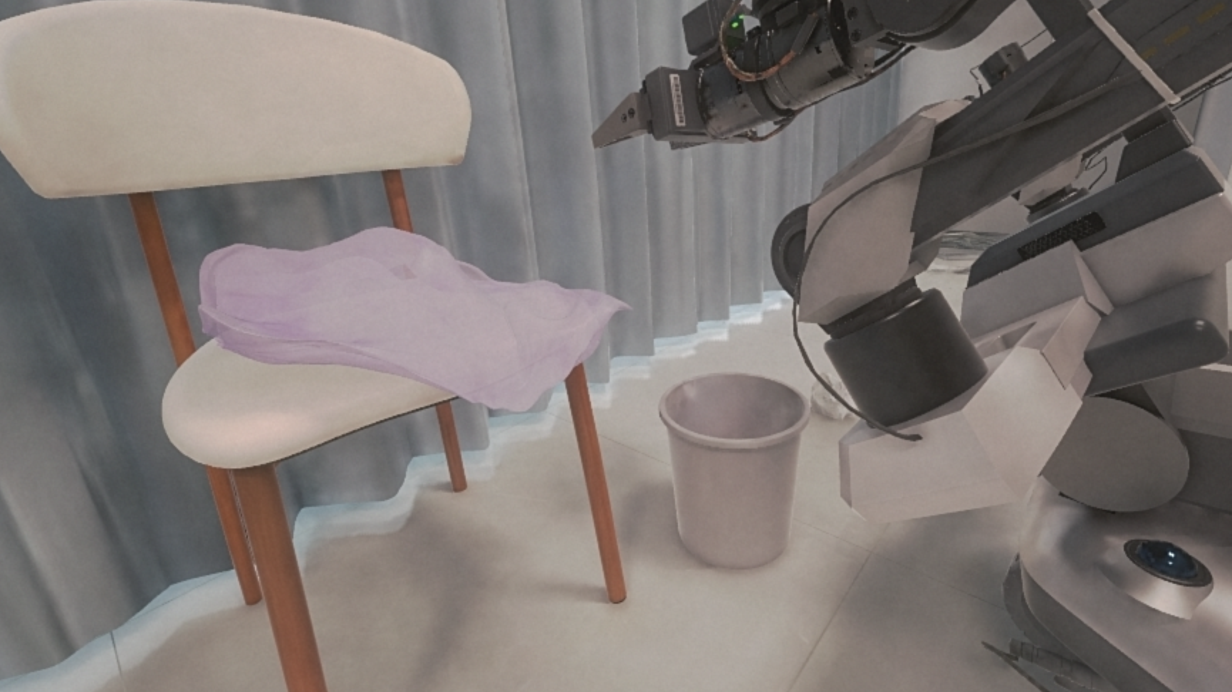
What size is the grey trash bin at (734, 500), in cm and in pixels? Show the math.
Actual span ≈ 30.9 cm
Edge pixels: (734, 371), (734, 569)
Apparent span = 569 - 371 = 198 px
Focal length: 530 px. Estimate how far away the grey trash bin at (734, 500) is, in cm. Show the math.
Distance from the camera = focal length · actual span / apparent span = 530 · 30.9 / 198 = 82.7 cm
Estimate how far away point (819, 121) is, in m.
2.197
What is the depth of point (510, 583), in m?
0.814
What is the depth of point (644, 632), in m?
0.719
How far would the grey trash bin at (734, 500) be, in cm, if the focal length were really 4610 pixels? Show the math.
Distance from the camera = focal length · actual span / apparent span = 4610 · 30.9 / 198 = 719.4 cm
